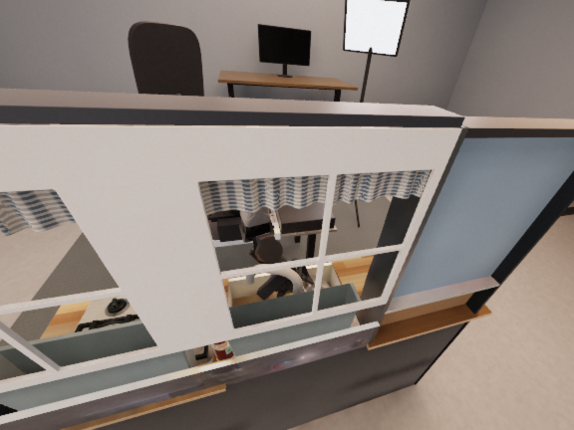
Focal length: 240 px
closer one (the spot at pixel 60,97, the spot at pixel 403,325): spot at pixel 60,97
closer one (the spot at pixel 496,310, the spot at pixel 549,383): spot at pixel 549,383
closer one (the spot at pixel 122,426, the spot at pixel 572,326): spot at pixel 122,426
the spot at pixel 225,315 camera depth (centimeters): 36
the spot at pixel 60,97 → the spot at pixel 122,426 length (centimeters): 61
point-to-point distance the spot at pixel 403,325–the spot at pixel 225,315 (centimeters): 47
